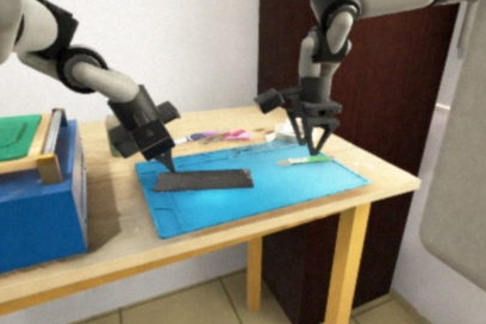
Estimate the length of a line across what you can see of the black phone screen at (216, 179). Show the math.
Real size ≈ 16.1 cm
Edge pixels: (156, 182), (252, 178)
Size in the image = √((252 − 156)² + (182 − 178)²) = 96 px
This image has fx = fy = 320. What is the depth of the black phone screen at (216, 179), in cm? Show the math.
Depth = focal length × real size / size in the image = 320 × 16.1 / 96 = 53.7 cm
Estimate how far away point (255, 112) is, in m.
0.966
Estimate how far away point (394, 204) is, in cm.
119.7
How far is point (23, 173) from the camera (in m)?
0.369
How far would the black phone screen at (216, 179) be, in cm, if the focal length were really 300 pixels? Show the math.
Depth = focal length × real size / size in the image = 300 × 16.1 / 96 = 50.3 cm
